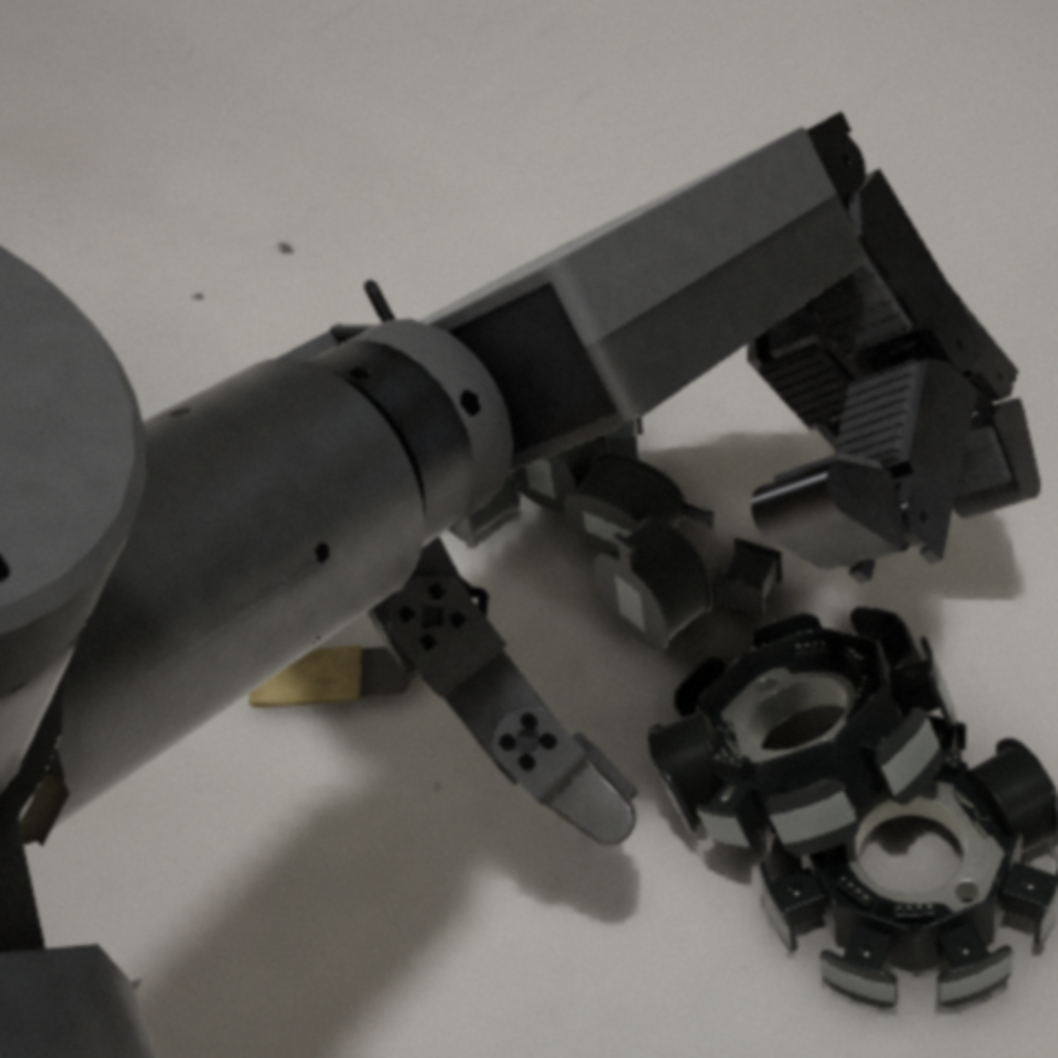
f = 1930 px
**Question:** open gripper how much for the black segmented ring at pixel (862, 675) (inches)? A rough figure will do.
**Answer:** 3 inches

